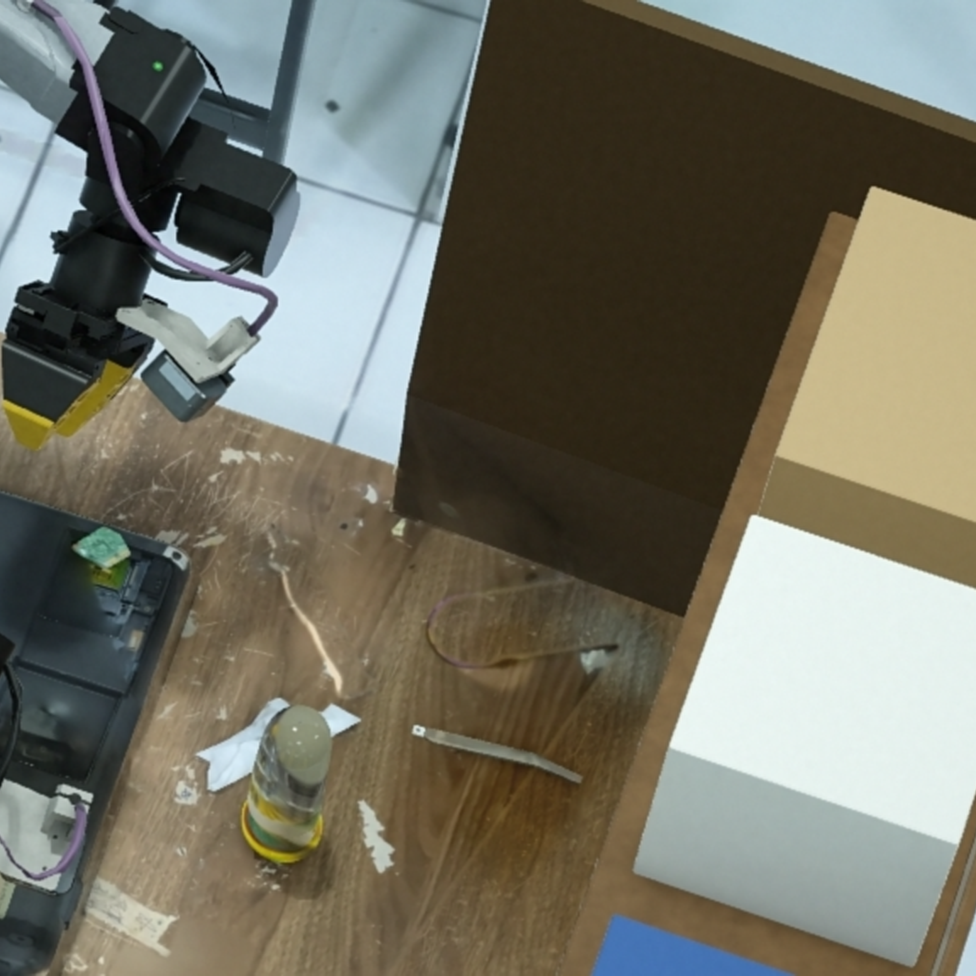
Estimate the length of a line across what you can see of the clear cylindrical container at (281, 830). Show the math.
Actual size: about 4.9 cm
Opposite edges: (242, 824), (319, 837)
Size in pixels = sqrt((319 - 242)^2 + (837 - 824)^2) = 78 px
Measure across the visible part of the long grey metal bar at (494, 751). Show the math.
Actual size: about 10.9 cm
Opposite edges: (413, 728), (579, 775)
Size in pixels = sqrt((579 - 413)^2 + (775 - 728)^2) = 173 px
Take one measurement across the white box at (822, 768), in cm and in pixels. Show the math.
Actual size: about 20.4 cm
Opposite edges: (772, 919), (892, 560)
Size in pixels = sqrt((892 - 772)^2 + (919 - 560)^2) = 379 px
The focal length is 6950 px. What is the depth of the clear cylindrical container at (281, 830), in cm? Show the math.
Distance from the camera = focal length * actual size / size in pixels = 6950 * 4.9 / 78 = 436.6 cm
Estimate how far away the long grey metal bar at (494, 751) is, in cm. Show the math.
Distance from the camera = focal length * actual size / size in pixels = 6950 * 10.9 / 173 = 437.9 cm
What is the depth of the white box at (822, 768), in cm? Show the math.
Distance from the camera = focal length * actual size / size in pixels = 6950 * 20.4 / 379 = 374.1 cm
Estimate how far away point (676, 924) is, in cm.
373.9
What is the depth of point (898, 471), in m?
3.811
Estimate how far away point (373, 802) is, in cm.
437.0
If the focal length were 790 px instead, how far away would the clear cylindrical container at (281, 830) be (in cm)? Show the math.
Distance from the camera = focal length * actual size / size in pixels = 790 * 4.9 / 78 = 49.6 cm
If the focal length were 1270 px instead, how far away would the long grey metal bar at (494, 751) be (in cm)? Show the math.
Distance from the camera = focal length * actual size / size in pixels = 1270 * 10.9 / 173 = 80.0 cm
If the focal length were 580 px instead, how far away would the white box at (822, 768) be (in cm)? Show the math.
Distance from the camera = focal length * actual size / size in pixels = 580 * 20.4 / 379 = 31.2 cm
